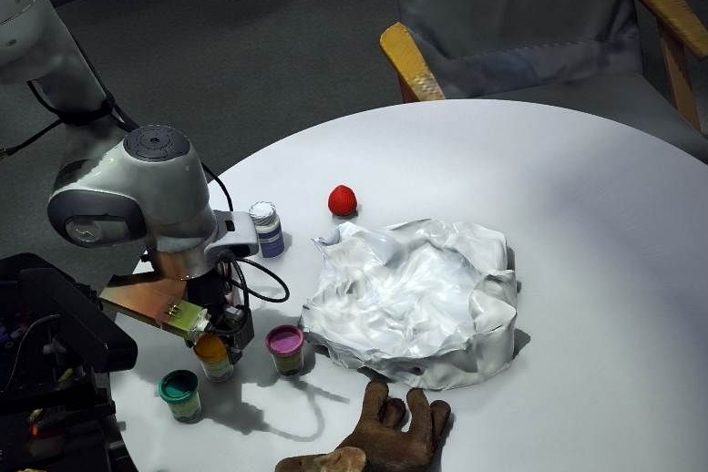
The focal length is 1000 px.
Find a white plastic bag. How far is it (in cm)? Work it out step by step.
Position in the image: (454, 291)
Edge pixels: (317, 292), (517, 312)
Apparent size = sqrt((517 - 317)^2 + (312 - 292)^2) = 201 px
Actual size: about 28.3 cm
Distance = focal length * actual size / apparent size = 1000 * 28.3 / 201 = 140.8 cm
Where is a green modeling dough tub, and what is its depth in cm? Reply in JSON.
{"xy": [179, 413], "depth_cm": 128.2}
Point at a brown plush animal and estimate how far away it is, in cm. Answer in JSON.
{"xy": [376, 442], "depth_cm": 119.5}
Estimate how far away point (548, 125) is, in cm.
174.9
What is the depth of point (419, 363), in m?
1.286
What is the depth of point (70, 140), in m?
1.184
